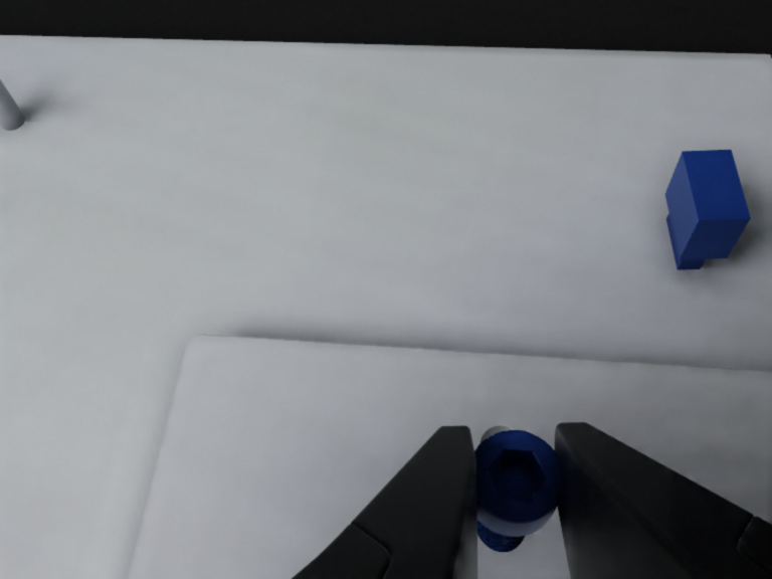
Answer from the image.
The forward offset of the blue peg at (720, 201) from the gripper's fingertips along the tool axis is 8.6 centimeters.
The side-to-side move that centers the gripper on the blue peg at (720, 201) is 5.7 centimeters to the right.
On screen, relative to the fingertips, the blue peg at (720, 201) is higher.
